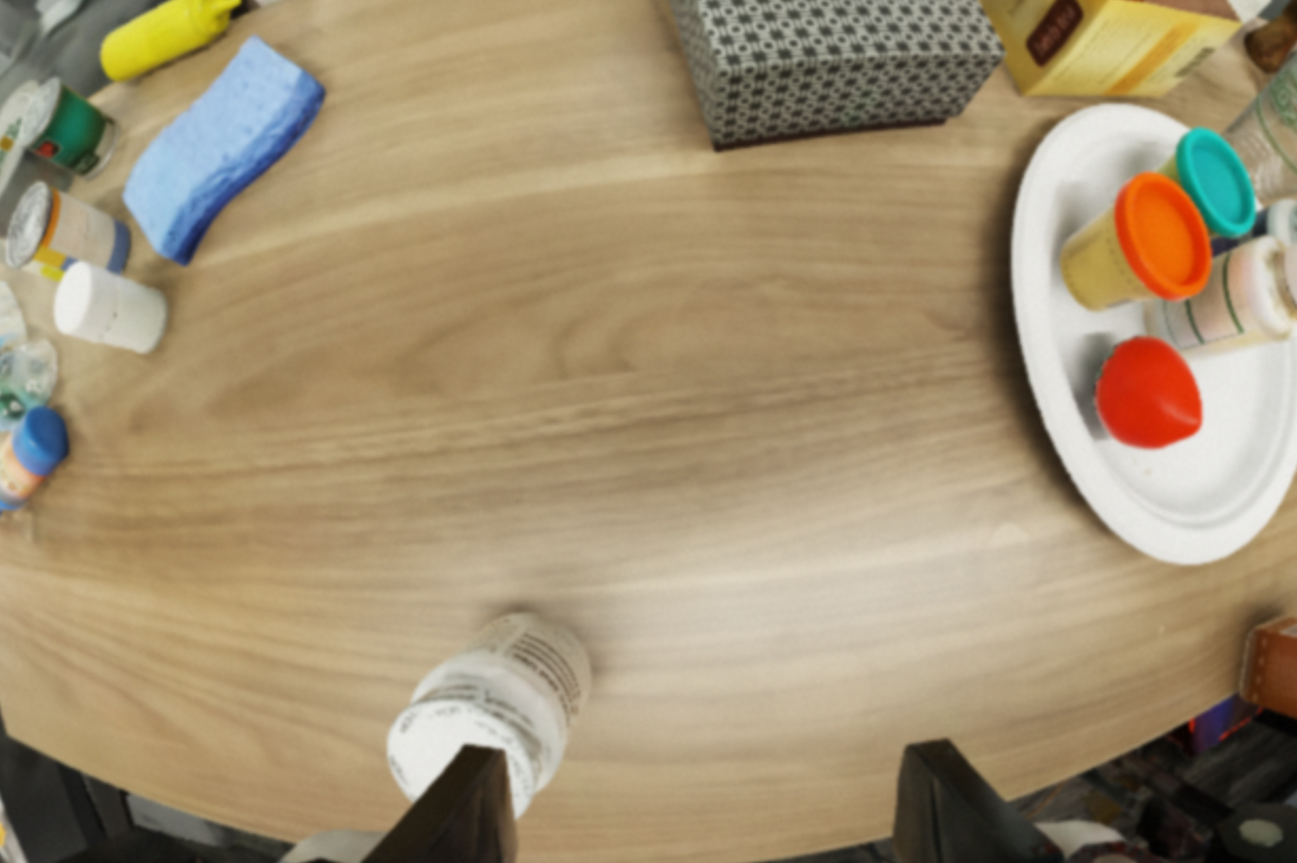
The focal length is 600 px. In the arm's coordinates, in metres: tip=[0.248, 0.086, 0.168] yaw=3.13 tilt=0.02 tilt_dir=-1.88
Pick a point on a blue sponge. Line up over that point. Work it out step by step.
Blue sponge: at (189, 191)
Spot straight below the gripper: (692, 614)
Error right in the picture: about -0.233 m
Error up in the picture: about 0.172 m
Picture right, in the arm's axes = (cos(yaw), sin(yaw)) = (cos(3.13), sin(3.13)) = (-1.000, 0.012)
Picture up, in the arm's axes = (-sin(yaw), cos(yaw)) = (-0.012, -1.000)
Move = error right * picture right + error up * picture up = -0.233 * (-1.000, 0.012) + 0.172 * (-0.012, -1.000) = (0.231, -0.175) m
Target = tip + move = (0.248, 0.086) + (0.231, -0.175) = (0.479, -0.089) m
Length of the move = sqrt(0.231^2 + (-0.175)^2) = 0.290 m
Lined up to begin with (within 0.02 m)? 0.290 >= 0.02, so no
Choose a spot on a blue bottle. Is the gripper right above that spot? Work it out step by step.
Blue bottle: at (34, 438)
Spot straight below the gripper: (692, 614)
Error right in the picture: about -0.345 m
Error up in the picture: about 0.053 m
Picture right, in the arm's axes = (cos(yaw), sin(yaw)) = (cos(3.13), sin(3.13)) = (-1.000, 0.012)
Picture up, in the arm's axes = (-sin(yaw), cos(yaw)) = (-0.012, -1.000)
Move = error right * picture right + error up * picture up = -0.345 * (-1.000, 0.012) + 0.053 * (-0.012, -1.000) = (0.344, -0.057) m
Target = tip + move = (0.248, 0.086) + (0.344, -0.057) = (0.592, 0.029) m
Length of the move = sqrt(0.344^2 + (-0.057)^2) = 0.349 m
Lined up (within 0.02 m)? 0.349 >= 0.02, so no
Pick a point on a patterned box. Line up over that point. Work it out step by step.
Patterned box: at (788, 24)
Spot straight below the gripper: (692, 614)
Error right in the picture: about 0.032 m
Error up in the picture: about 0.196 m
Picture right, in the arm's axes = (cos(yaw), sin(yaw)) = (cos(3.13), sin(3.13)) = (-1.000, 0.012)
Picture up, in the arm's axes = (-sin(yaw), cos(yaw)) = (-0.012, -1.000)
Move = error right * picture right + error up * picture up = 0.032 * (-1.000, 0.012) + 0.196 * (-0.012, -1.000) = (-0.034, -0.196) m
Target = tip + move = (0.248, 0.086) + (-0.034, -0.196) = (0.214, -0.110) m
Length of the move = sqrt((-0.034)^2 + (-0.196)^2) = 0.199 m
Lined up to begin with (within 0.02 m)? 0.199 >= 0.02, so no
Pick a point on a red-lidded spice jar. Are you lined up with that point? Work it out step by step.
Red-lidded spice jar: at (1276, 660)
Spot straight below the gripper: (692, 614)
Error right in the picture: about 0.300 m
Error up in the picture: about -0.059 m
Picture right, in the arm's axes = (cos(yaw), sin(yaw)) = (cos(3.13), sin(3.13)) = (-1.000, 0.012)
Picture up, in the arm's axes = (-sin(yaw), cos(yaw)) = (-0.012, -1.000)
Move = error right * picture right + error up * picture up = 0.300 * (-1.000, 0.012) + (-0.059) * (-0.012, -1.000) = (-0.299, 0.063) m
Target = tip + move = (0.248, 0.086) + (-0.299, 0.063) = (-0.051, 0.149) m
Length of the move = sqrt((-0.299)^2 + 0.063^2) = 0.306 m
Lined up (within 0.02 m)? 0.306 >= 0.02, so no
